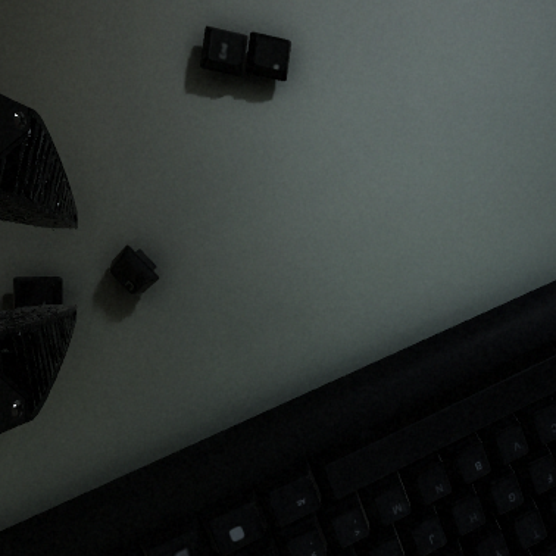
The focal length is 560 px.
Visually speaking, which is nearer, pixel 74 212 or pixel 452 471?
pixel 74 212

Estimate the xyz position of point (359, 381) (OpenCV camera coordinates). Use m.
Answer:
(0.034, 0.043, 0.233)

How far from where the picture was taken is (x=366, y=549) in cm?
22.1

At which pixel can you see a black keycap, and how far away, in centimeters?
[221, 53], 22.5 centimeters

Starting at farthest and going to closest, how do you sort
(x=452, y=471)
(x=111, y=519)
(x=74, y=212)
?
(x=452, y=471)
(x=111, y=519)
(x=74, y=212)

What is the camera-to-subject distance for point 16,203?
14.4 centimetres

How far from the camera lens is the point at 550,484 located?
23.8 centimetres

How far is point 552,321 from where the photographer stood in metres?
0.246

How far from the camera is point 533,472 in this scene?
0.774 ft

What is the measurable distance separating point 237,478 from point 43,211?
4.90 inches

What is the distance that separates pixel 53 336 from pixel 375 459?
130mm

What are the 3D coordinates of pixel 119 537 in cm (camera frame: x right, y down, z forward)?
(-5.9, 9.6, 20.7)

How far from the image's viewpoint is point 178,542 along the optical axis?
20.4 centimetres

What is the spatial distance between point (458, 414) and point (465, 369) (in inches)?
0.78

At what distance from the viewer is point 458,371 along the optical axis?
236 mm

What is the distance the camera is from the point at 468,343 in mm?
240

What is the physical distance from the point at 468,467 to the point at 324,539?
0.214 feet

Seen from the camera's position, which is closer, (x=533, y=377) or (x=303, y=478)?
(x=303, y=478)
